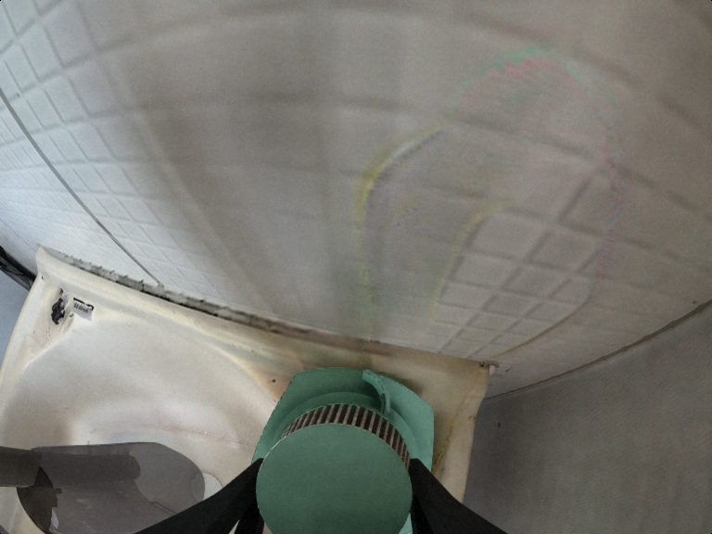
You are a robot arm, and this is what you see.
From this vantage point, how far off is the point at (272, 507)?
70 millimeters
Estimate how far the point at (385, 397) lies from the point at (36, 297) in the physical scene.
416 millimeters
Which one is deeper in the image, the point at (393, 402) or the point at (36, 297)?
The point at (36, 297)
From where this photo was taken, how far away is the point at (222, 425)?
344 millimeters
